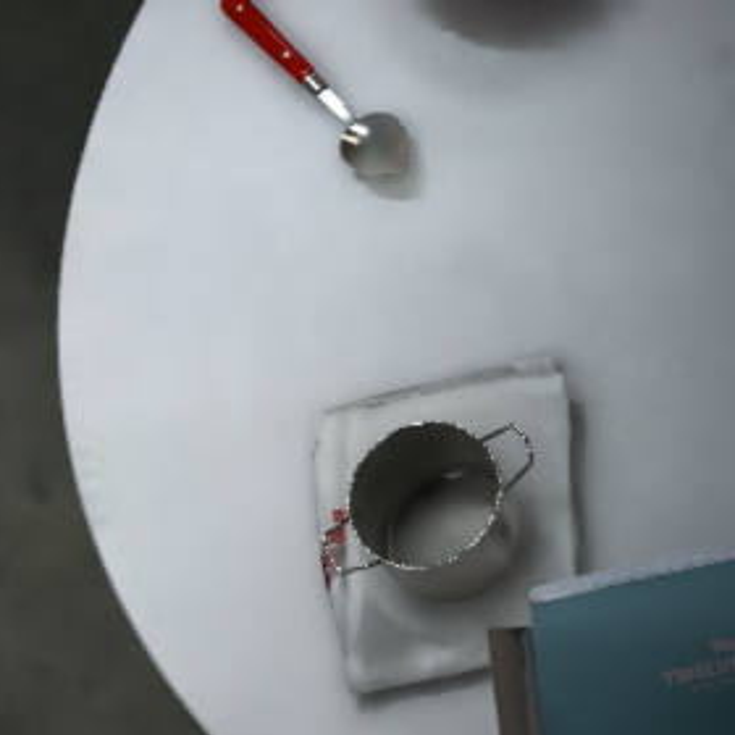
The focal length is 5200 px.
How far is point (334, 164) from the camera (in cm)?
320.3
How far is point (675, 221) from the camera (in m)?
3.105
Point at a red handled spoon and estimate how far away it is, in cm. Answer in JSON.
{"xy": [374, 132], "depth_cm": 319.9}
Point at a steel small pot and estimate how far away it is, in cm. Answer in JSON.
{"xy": [460, 547], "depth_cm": 305.3}
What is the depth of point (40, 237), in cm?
414.5
